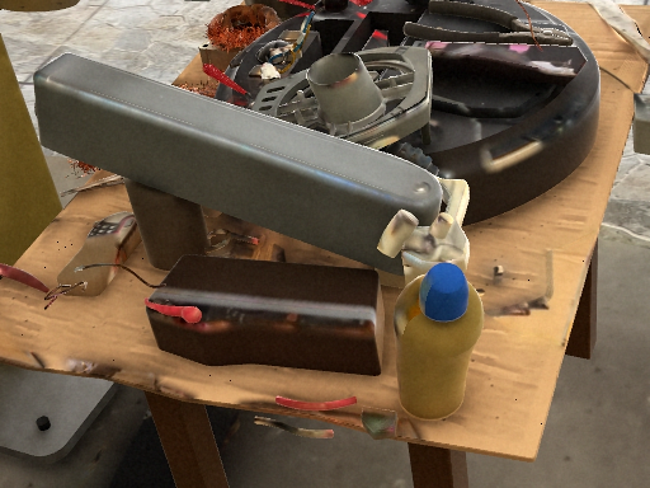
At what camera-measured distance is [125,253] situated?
905 mm

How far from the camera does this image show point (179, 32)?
7.910 feet

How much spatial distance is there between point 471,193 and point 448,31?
0.179 metres

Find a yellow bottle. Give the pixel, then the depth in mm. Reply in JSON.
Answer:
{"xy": [423, 346], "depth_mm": 662}

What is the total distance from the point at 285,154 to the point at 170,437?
33.8 centimetres

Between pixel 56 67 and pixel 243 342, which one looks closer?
pixel 243 342

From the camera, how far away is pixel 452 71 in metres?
0.921

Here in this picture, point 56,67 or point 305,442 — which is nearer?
point 56,67

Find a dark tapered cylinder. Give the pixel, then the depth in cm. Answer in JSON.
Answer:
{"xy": [177, 233], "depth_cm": 86.7}

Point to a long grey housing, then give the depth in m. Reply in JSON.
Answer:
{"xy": [202, 149], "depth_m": 0.807}

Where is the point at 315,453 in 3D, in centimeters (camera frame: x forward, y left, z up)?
(129.7, 1.1, -24.8)

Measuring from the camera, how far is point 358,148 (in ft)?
2.627

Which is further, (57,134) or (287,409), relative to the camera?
(57,134)

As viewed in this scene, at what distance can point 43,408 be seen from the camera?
4.533 ft

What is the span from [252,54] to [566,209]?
1.086 feet

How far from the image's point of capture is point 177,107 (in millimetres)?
826

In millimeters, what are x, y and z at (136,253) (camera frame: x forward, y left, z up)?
(916, 158, -8)

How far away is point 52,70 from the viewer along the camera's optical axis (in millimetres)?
858

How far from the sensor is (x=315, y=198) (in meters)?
0.783

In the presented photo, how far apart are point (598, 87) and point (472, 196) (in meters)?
0.159

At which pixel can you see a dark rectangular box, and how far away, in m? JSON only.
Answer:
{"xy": [202, 318], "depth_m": 0.777}
